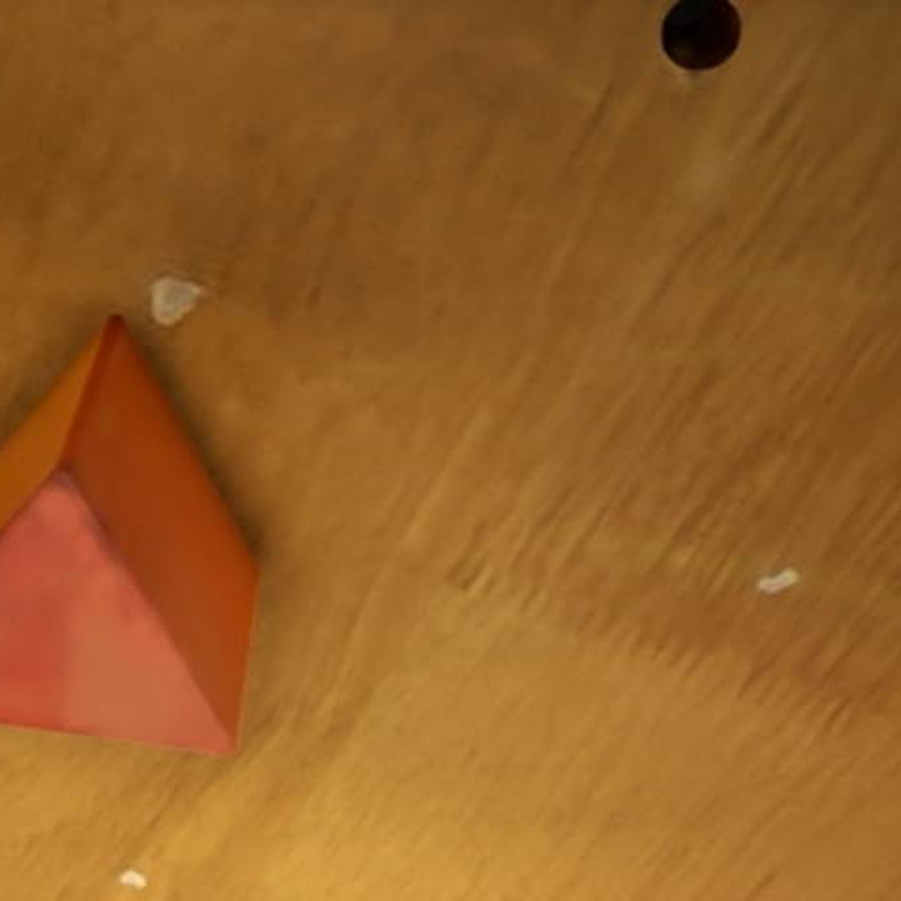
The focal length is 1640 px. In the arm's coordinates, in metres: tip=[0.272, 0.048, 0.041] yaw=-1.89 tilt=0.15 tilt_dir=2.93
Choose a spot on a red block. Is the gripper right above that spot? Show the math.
Red block: at (122, 543)
Going straight down, the gripper lands at: (337, 41)
Offset right in the picture ≈ -0.025 m
Offset up in the picture ≈ -0.047 m
Picture right, in the arm's axes = (cos(yaw), sin(yaw)) = (cos(-1.89), sin(-1.89)) = (-0.314, -0.949)
Picture up, in the arm's axes = (-sin(yaw), cos(yaw)) = (0.949, -0.314)
Move = offset right × picture right + offset up × picture up = -0.025 × (-0.314, -0.949) + (-0.047) × (0.949, -0.314) = (-0.037, 0.038) m
Target = tip + move = (0.272, 0.048) + (-0.037, 0.038) = (0.235, 0.086) m
Length of the move = √((-0.037)² + 0.038²) = 0.053 m
Lined up (within 0.02 m)? 0.053 ≥ 0.02, so no
